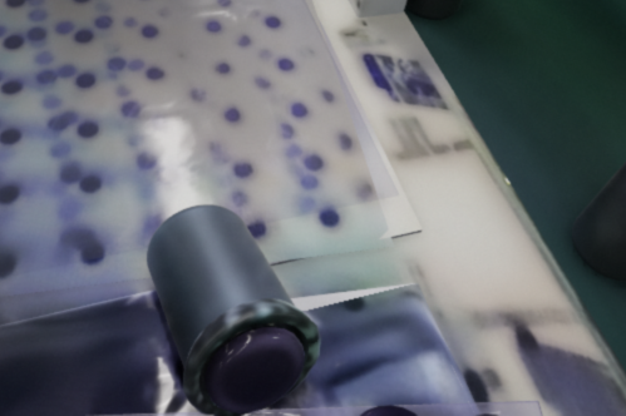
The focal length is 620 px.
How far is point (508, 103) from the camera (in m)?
0.522
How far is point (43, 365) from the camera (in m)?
0.317
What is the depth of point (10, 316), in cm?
34.4
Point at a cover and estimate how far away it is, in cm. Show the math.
Position in the image: (266, 351)
Endpoints: (208, 393), (302, 346)
Apparent span = √((302 - 208)² + (393 - 346)²) = 105 px
Actual span ≈ 4.6 cm
Distance = focal length · actual span / apparent span = 620 · 4.6 / 105 = 27.2 cm
